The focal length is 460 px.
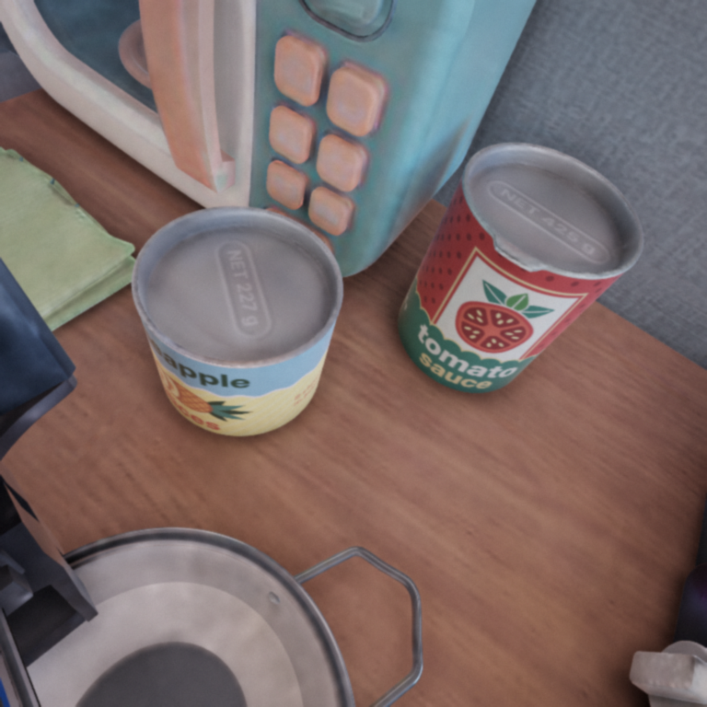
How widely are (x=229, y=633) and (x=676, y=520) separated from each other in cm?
18.4

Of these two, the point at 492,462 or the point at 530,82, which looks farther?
the point at 530,82

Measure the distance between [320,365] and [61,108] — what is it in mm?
221

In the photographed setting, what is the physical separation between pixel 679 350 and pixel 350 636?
232 millimetres

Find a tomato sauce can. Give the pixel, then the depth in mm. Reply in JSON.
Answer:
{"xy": [472, 313], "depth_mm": 166}

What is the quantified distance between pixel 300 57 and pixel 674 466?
22.7 centimetres

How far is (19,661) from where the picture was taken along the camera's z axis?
7.3cm

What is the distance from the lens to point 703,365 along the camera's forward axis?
0.253 metres

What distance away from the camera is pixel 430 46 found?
0.125 m

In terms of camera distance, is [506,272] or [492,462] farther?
[492,462]

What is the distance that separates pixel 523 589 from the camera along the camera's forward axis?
0.549 ft

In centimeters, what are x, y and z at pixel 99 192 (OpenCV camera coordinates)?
(-12.5, -7.9, 22.5)

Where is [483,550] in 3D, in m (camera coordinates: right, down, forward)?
(0.049, 0.074, 0.172)

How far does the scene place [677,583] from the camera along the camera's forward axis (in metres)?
0.180

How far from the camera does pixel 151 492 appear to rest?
6.28 inches

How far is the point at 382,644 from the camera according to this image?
0.490ft

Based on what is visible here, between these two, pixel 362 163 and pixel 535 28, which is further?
pixel 535 28

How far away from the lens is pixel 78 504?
6.03 inches
